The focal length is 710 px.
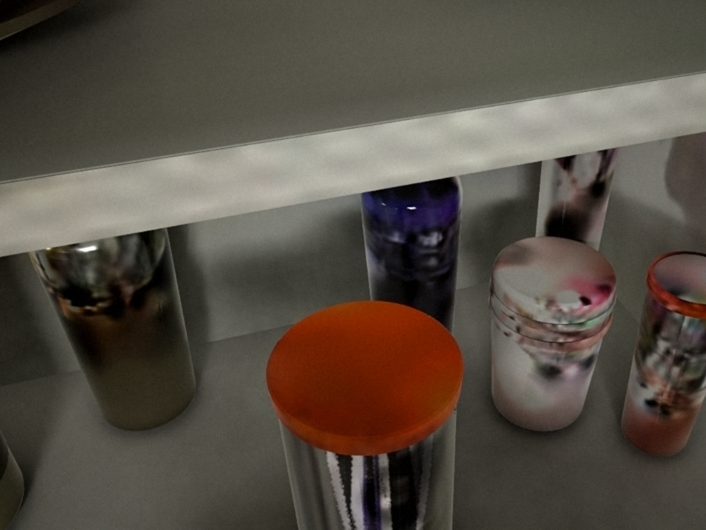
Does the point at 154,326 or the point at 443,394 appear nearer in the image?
the point at 443,394

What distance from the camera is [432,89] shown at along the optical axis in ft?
0.601

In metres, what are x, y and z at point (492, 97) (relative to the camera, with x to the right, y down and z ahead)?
(0.035, -0.042, 0.177)

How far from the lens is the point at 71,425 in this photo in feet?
1.443

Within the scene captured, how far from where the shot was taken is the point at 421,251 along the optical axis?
373mm

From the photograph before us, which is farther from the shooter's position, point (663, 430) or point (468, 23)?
point (663, 430)

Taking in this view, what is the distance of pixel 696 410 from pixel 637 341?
0.050 meters

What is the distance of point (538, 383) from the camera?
1.258 feet

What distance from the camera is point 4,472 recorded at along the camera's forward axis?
377 millimetres

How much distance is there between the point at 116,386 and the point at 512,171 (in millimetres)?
283

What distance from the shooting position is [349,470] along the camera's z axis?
26.0 centimetres

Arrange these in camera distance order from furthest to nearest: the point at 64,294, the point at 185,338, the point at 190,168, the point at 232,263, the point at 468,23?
the point at 232,263 → the point at 185,338 → the point at 64,294 → the point at 468,23 → the point at 190,168

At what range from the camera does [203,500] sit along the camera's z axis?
38.9 cm

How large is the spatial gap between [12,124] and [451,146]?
109 mm

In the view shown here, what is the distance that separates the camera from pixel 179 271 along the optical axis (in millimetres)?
456

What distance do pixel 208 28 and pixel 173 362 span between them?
233 millimetres

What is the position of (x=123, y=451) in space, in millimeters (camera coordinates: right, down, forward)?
(-134, 109, 421)
